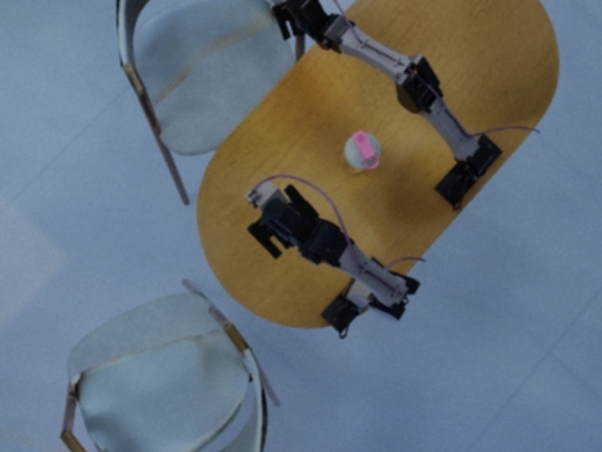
distance point (231, 417) to the armchair at (209, 73)	0.97m
Euclidean point (312, 246)–point (220, 349)	0.80m
the armchair at (209, 73) depth estimate	2.34m
sensor-to-point (231, 417) distance	2.26m
point (128, 439) observed depth	2.22m
camera depth of point (429, 100)	1.98m
